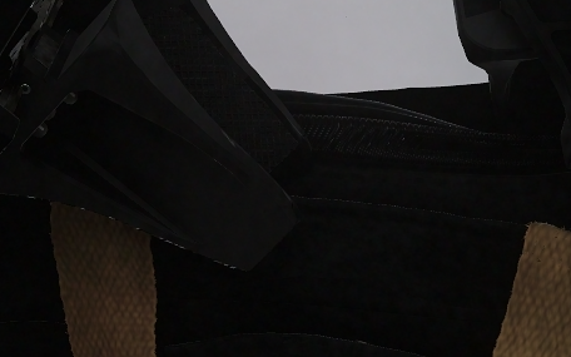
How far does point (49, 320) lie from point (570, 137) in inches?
6.27

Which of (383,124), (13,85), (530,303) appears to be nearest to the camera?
(13,85)

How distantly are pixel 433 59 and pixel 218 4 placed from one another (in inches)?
4.17

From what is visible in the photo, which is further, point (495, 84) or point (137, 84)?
point (495, 84)

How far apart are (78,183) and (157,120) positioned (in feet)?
0.09

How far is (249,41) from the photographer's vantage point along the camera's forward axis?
0.90 metres

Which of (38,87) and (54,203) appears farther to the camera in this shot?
(54,203)

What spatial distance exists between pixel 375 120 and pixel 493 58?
6.1 centimetres

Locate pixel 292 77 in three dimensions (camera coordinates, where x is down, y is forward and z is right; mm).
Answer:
(-43, 880, 3)

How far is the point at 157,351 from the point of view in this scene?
0.54 meters

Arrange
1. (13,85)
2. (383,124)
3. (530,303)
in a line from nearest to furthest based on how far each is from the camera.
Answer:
1. (13,85)
2. (530,303)
3. (383,124)

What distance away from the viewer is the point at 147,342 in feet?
1.72

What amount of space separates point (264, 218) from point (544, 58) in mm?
80

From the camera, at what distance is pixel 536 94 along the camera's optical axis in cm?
53.5

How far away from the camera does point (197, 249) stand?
1.636 feet

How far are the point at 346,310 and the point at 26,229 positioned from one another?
0.278 feet

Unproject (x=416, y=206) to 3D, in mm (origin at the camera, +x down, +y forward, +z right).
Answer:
(7, 525, 33)

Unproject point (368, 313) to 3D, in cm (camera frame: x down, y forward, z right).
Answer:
(3.5, 53.1, 2.1)

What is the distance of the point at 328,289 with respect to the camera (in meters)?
0.53

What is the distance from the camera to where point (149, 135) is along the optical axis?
48.5 cm

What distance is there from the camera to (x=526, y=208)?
0.52 metres

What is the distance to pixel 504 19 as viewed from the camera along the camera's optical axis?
0.48 m
